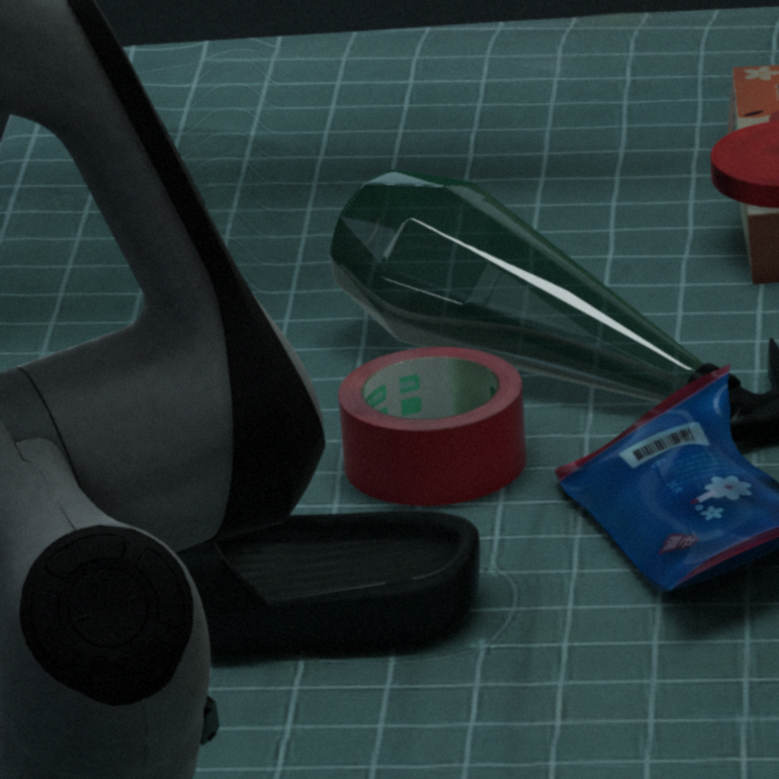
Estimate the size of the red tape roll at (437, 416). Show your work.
Actual span ≈ 10.1 cm
Opposite edges: (341, 434), (524, 418)
Span in pixels = √((524 - 341)² + (434 - 418)²) = 184 px
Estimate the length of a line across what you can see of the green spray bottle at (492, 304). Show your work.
Actual span ≈ 18.8 cm
Opposite edges: (352, 194), (598, 388)
Span in pixels = √((598 - 352)² + (388 - 194)²) = 313 px
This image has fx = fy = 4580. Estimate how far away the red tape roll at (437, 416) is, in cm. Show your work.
Depth = focal length · actual span / span in pixels = 4580 · 10.1 / 184 = 251.4 cm
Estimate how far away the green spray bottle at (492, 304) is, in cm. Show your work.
Depth = focal length · actual span / span in pixels = 4580 · 18.8 / 313 = 275.1 cm
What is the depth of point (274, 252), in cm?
279.0
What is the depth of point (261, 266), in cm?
277.3
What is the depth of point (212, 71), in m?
3.045
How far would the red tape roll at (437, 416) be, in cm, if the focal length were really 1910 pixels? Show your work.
Depth = focal length · actual span / span in pixels = 1910 · 10.1 / 184 = 104.8 cm
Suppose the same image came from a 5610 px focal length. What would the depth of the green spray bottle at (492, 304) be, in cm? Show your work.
Depth = focal length · actual span / span in pixels = 5610 · 18.8 / 313 = 337.0 cm
